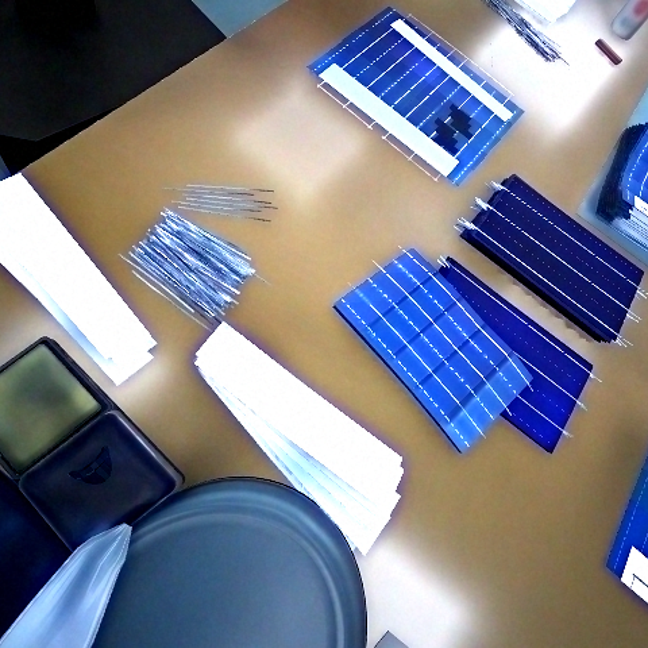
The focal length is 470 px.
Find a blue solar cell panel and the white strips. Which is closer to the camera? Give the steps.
Blue solar cell panel: pixel (420, 93), depth ≈ 55.5 cm
White strips: pixel (323, 443), depth ≈ 35.9 cm
Compare the depths: 35.9 < 55.5
Answer: white strips
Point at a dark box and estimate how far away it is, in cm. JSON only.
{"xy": [116, 452], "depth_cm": 30.6}
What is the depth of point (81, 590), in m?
0.269
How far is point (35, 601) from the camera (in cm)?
26.3
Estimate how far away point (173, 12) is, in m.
1.190
